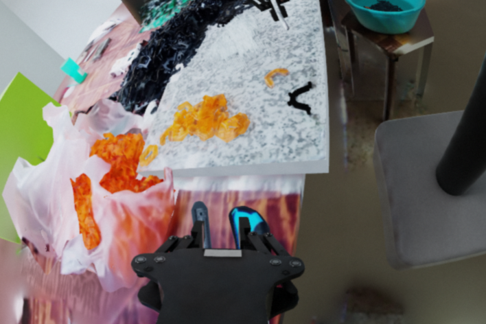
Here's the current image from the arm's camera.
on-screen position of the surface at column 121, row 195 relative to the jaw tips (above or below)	above
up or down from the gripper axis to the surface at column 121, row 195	down
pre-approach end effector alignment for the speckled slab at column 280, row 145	6.8 cm right / 4.7 cm up
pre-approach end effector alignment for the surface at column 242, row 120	2.3 cm right / 7.6 cm up
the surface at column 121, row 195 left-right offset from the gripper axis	14.5 cm left
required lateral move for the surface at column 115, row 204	left
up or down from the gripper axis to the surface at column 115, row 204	down
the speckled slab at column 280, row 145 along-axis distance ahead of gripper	12.9 cm
